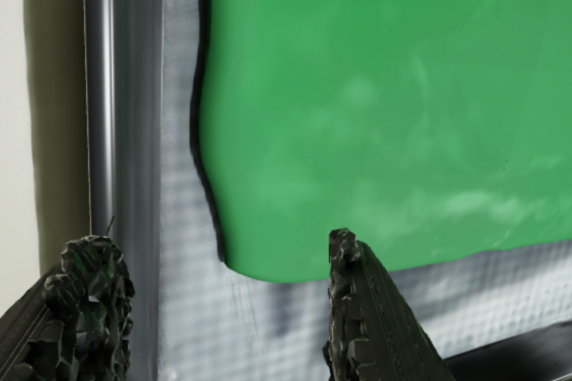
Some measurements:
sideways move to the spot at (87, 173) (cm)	3.8 to the left
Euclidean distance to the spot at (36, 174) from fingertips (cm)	8.2
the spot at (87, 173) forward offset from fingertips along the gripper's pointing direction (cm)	6.2
